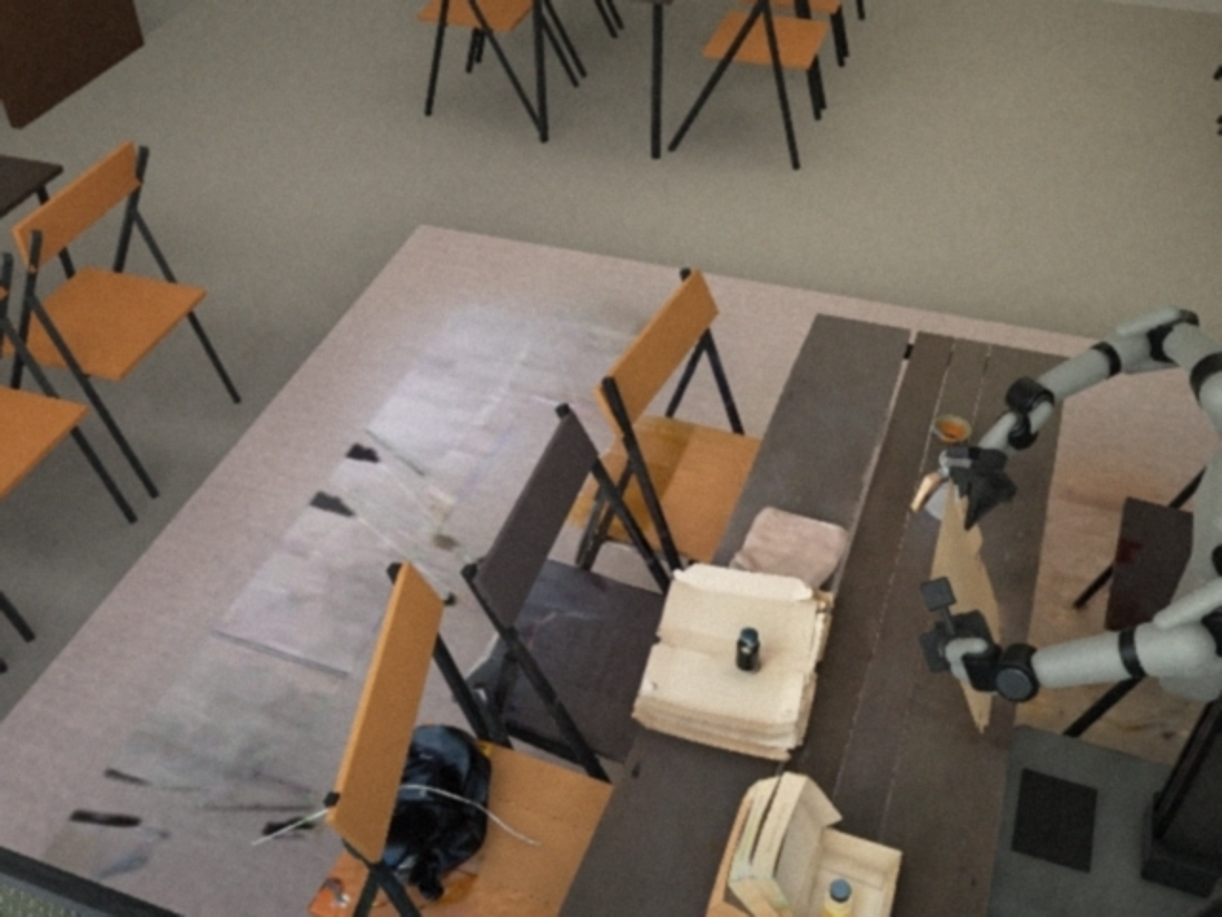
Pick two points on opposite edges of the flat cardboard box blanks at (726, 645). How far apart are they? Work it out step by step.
Real size ≈ 26.7 cm
Opposite edges: (657, 632), (805, 660)
Size in pixels = √((805 − 657)² + (660 − 632)²) = 151 px
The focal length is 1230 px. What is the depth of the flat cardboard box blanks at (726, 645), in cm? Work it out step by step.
Depth = focal length × real size / size in pixels = 1230 × 26.7 / 151 = 217.5 cm
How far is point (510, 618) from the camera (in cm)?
218.0
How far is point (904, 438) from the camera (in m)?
2.637
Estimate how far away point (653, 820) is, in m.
1.953
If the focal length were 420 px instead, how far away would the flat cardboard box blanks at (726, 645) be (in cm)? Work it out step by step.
Depth = focal length × real size / size in pixels = 420 × 26.7 / 151 = 74.3 cm
